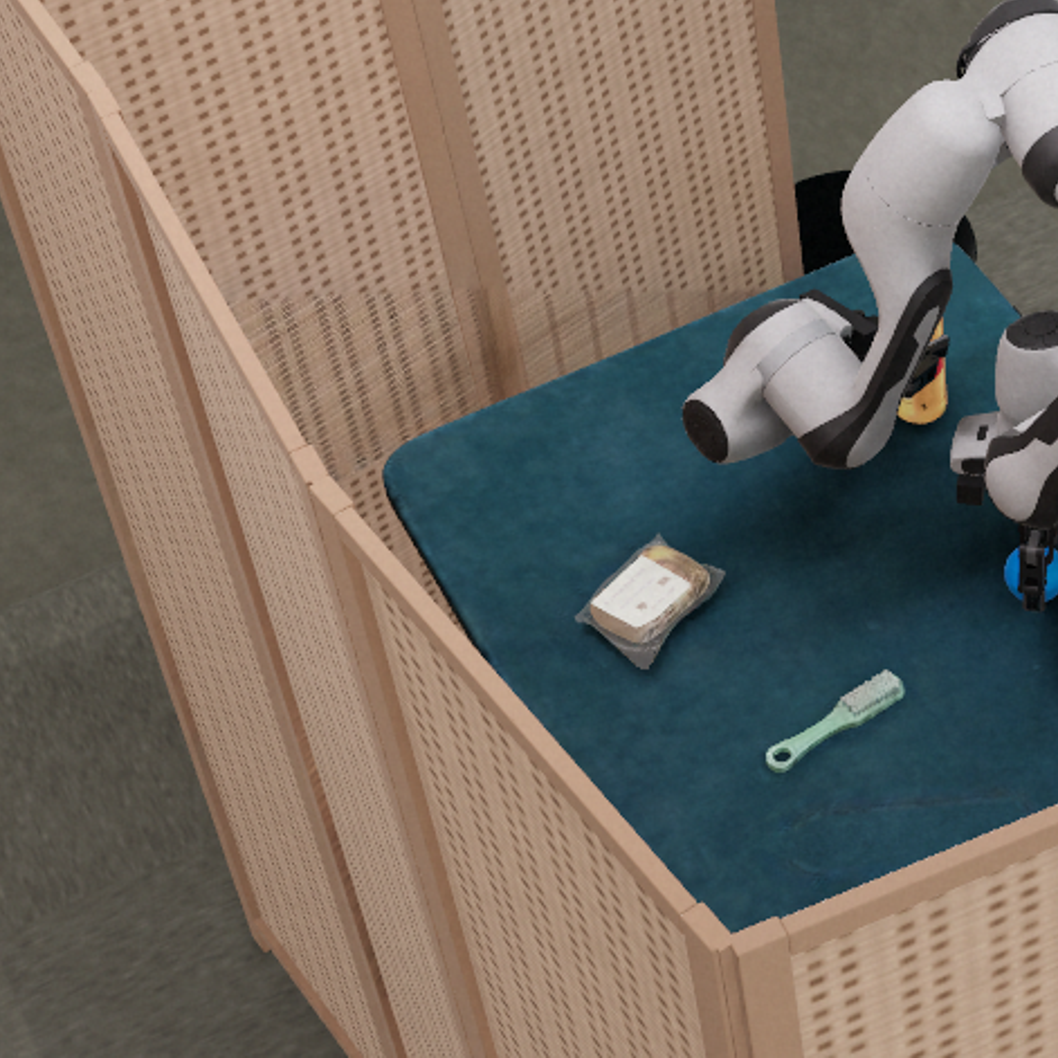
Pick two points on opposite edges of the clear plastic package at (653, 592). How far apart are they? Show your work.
Physical size ≈ 12.5 cm
Edges: (611, 642), (686, 555)
Size in pixels = √((686 - 611)² + (642 - 555)²) = 115 px
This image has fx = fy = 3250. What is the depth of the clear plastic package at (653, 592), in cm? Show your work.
Distance = focal length × physical size / size in pixels = 3250 × 12.5 / 115 = 353.3 cm
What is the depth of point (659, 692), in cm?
329.7
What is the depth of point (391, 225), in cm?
345.4
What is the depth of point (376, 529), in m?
3.733
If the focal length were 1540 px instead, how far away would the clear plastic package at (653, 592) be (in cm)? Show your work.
Distance = focal length × physical size / size in pixels = 1540 × 12.5 / 115 = 167.4 cm
